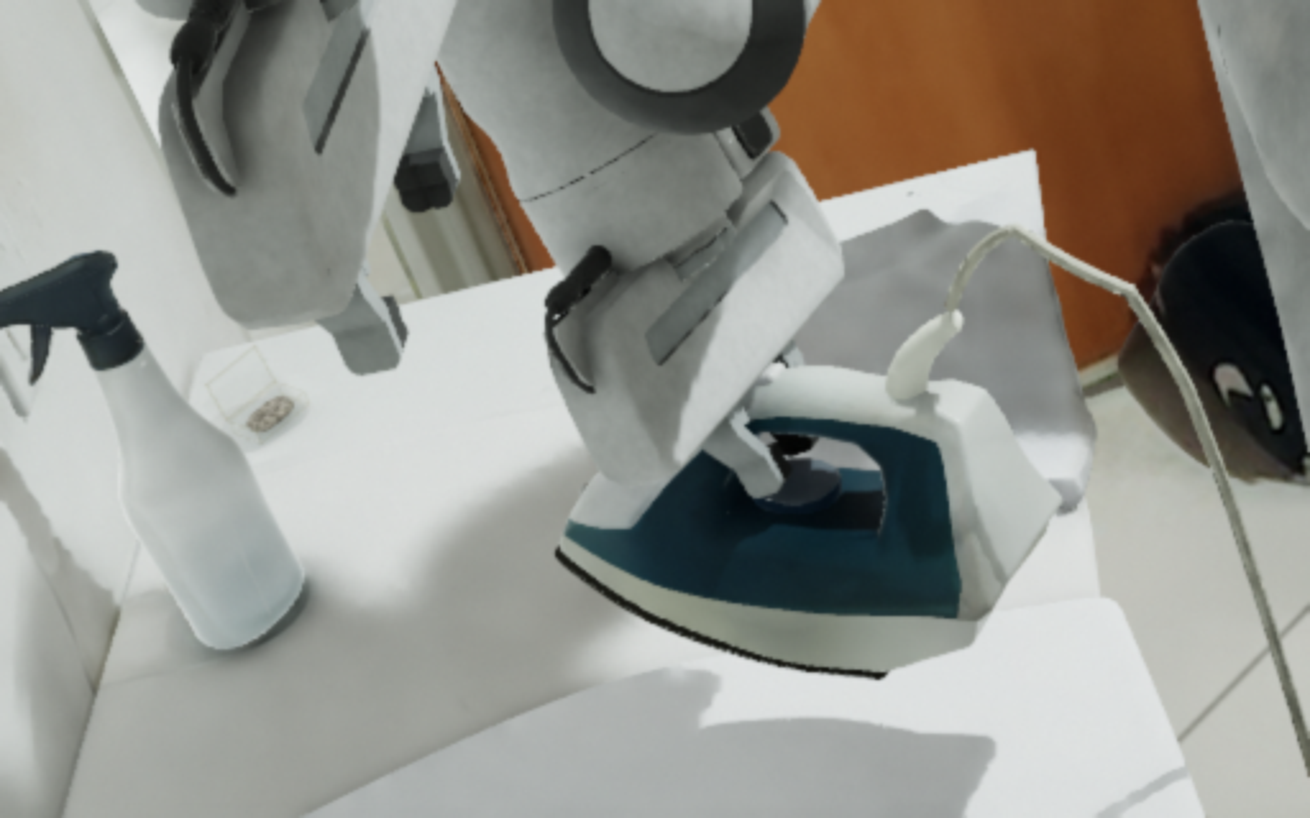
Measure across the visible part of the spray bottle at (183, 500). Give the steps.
Real size ≈ 7.2 cm
Edges: (130, 527), (250, 467)
Apparent size = √((250 − 130)² + (527 − 467)²) = 134 px
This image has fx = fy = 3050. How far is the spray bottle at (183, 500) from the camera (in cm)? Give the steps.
Depth = focal length × real size / apparent size = 3050 × 7.2 / 134 = 163.9 cm
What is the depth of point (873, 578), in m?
1.317
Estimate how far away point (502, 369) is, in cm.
183.3
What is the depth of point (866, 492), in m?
1.367
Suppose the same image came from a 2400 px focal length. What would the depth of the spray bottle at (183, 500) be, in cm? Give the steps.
Depth = focal length × real size / apparent size = 2400 × 7.2 / 134 = 129.0 cm
